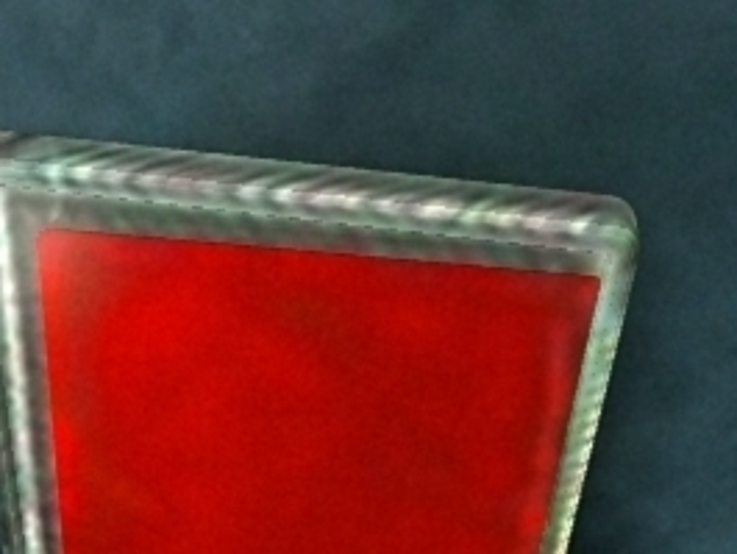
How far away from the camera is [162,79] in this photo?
123 mm

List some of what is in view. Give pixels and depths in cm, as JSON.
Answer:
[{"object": "red flat case", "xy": [287, 502], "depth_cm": 13.0}]

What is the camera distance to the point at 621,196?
0.406 feet

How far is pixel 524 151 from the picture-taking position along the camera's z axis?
0.403 ft

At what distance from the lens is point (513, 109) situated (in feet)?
0.398

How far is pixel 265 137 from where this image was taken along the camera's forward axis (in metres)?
0.125

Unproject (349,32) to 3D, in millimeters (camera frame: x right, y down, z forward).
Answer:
(-3, -28, 120)

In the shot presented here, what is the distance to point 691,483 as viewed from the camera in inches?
5.40

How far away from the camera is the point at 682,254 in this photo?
126 millimetres

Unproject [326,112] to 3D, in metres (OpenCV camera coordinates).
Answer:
(-0.006, -0.020, 0.123)

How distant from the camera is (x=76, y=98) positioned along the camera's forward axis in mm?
125
